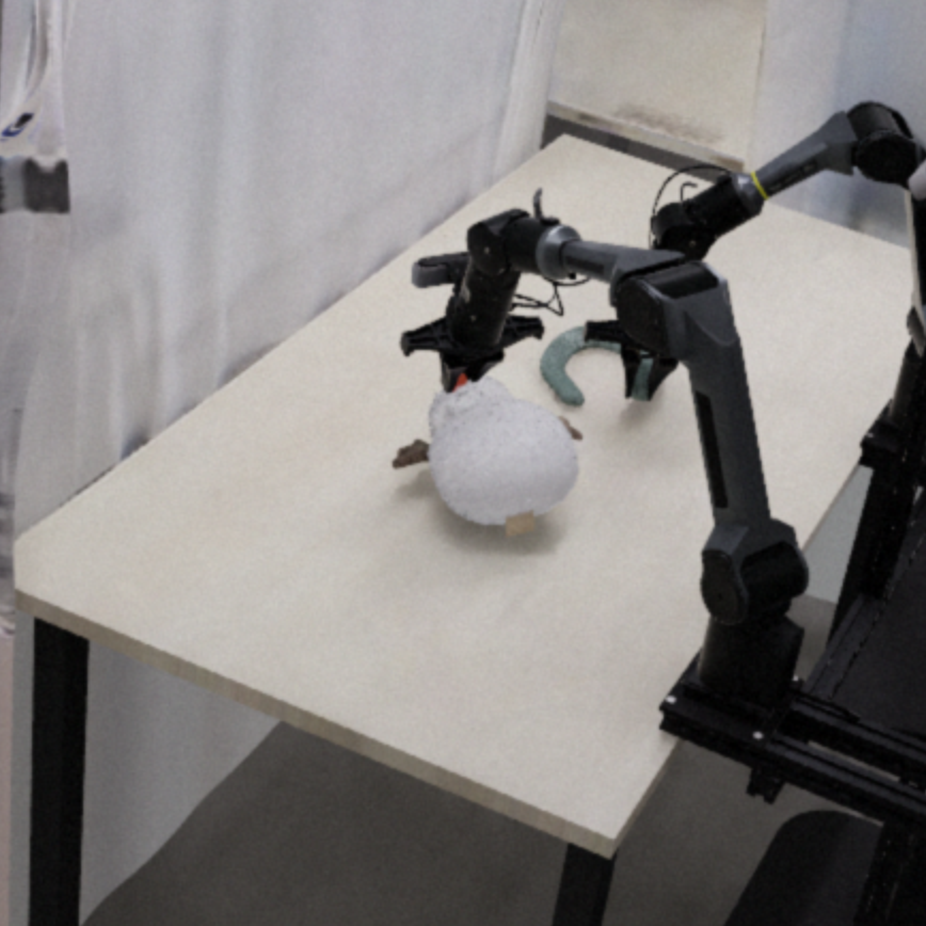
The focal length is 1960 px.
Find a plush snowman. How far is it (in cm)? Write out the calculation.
Pixel: (493, 461)
Edge pixels: (428, 414), (565, 500)
Apparent size = sqrt((565 - 428)^2 + (500 - 414)^2) = 162 px
Actual size: about 18.8 cm
Distance from the camera = focal length * actual size / apparent size = 1960 * 18.8 / 162 = 227.5 cm
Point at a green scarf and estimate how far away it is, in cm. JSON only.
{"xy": [551, 370], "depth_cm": 247.9}
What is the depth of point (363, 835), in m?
2.768
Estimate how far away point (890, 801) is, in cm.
188.7
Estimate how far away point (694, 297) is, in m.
1.862
